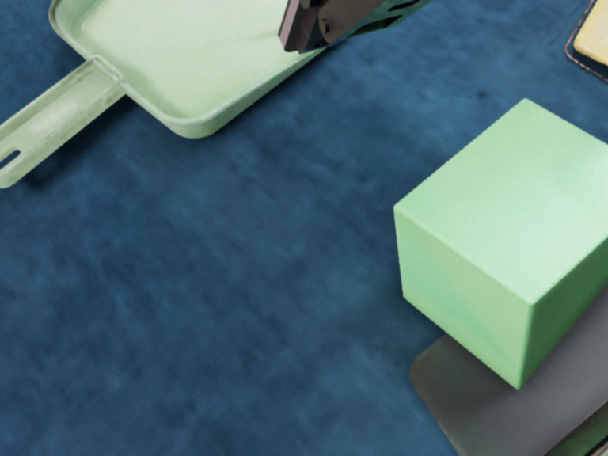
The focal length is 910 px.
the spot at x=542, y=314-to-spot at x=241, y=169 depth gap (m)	0.105
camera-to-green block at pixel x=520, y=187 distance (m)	0.318
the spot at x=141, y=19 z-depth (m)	0.459
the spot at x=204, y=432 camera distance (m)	0.368
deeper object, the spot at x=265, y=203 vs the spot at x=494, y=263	spot at x=265, y=203
